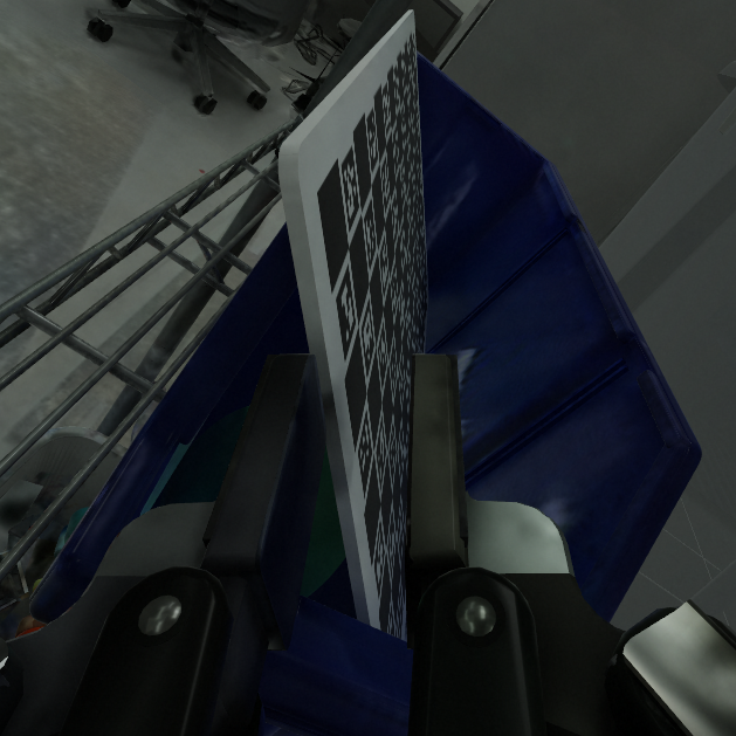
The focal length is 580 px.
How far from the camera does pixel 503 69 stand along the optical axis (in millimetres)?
1026

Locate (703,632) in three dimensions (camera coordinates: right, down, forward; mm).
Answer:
(32, 24, 55)

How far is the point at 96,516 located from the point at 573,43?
1.155 metres

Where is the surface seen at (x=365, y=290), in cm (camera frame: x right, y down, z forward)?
(0.1, -2.2, 14.4)

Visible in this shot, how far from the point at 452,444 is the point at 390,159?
14.3cm

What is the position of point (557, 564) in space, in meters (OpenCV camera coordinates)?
(0.023, 0.021, 0.068)

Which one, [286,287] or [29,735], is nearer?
[29,735]

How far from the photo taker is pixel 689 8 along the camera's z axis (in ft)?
2.930

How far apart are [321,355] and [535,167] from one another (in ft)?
1.118

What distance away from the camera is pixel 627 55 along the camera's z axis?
0.958 metres

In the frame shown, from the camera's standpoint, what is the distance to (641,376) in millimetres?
194

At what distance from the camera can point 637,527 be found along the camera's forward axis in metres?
0.171

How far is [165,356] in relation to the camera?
2.324 feet

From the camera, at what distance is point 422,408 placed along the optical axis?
0.278 feet

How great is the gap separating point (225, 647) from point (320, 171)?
70mm

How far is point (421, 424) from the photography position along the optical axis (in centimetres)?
8.2

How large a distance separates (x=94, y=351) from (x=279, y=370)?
17.9cm

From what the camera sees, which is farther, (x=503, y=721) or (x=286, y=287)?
(x=286, y=287)

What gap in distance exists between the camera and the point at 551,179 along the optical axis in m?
0.357

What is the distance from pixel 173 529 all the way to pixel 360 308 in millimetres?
73
